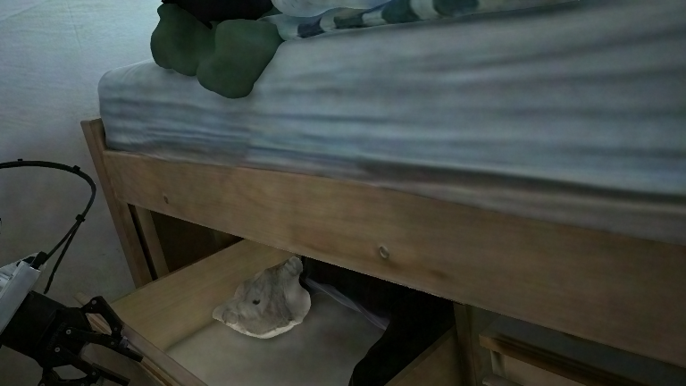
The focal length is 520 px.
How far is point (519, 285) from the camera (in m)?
0.420
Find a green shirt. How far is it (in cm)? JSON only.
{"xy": [179, 32], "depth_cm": 69.1}
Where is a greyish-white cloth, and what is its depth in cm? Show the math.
Position in the image: (258, 308)
Endpoints: (224, 323), (303, 287)
Size in pixels = sqrt((303 - 224)^2 + (323 - 287)^2) = 87 px
Actual size: about 16.8 cm
Distance = focal length * actual size / size in pixels = 520 * 16.8 / 87 = 100.4 cm
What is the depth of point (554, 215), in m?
0.371
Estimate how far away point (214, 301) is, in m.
1.086
